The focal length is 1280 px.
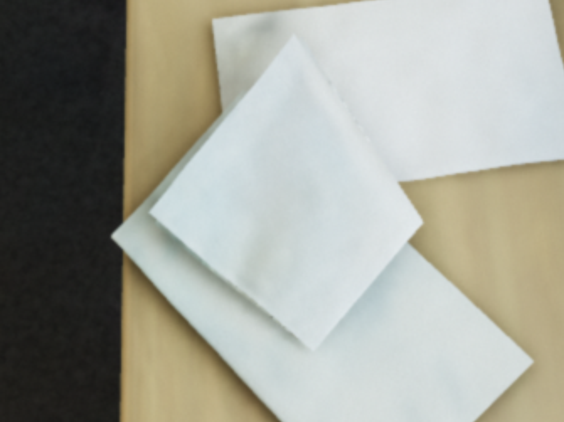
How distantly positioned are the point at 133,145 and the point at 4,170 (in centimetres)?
82.0

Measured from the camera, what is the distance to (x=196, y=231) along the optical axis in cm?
64.3

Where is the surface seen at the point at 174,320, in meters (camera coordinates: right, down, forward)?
(-0.055, 0.055, 0.654)

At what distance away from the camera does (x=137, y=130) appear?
0.692 meters

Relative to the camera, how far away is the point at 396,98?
700 millimetres

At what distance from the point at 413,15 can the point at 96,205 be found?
2.639 ft

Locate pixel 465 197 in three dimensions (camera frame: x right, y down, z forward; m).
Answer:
(0.099, -0.007, 0.686)

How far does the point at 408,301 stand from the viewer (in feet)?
2.149

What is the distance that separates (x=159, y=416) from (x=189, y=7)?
233 mm

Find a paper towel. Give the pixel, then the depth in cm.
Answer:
[418,392], 63.8 cm

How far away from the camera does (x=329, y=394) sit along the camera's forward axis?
63.5 centimetres

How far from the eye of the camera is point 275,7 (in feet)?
2.377

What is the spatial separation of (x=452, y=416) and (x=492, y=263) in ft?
0.286

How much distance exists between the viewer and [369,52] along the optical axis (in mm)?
709

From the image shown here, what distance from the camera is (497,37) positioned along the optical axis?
0.714m
